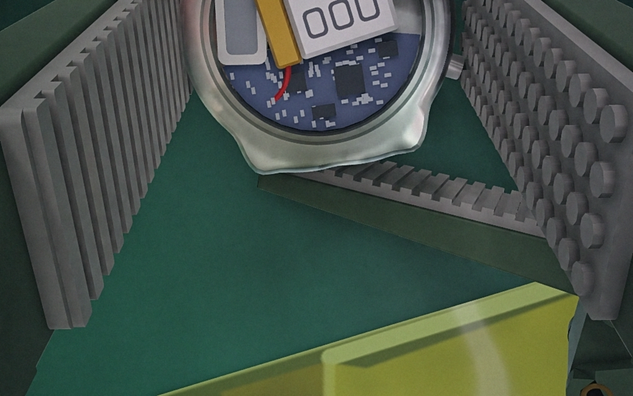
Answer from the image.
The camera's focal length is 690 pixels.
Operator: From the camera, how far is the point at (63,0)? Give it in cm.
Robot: around 8.4 cm
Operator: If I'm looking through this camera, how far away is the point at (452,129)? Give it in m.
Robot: around 0.175 m
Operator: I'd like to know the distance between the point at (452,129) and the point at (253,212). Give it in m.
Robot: around 0.055 m
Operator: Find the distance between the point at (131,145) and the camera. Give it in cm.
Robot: around 8.3 cm
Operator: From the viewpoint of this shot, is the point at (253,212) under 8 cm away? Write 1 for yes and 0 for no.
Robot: 0
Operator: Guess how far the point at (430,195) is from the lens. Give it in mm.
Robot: around 141 mm
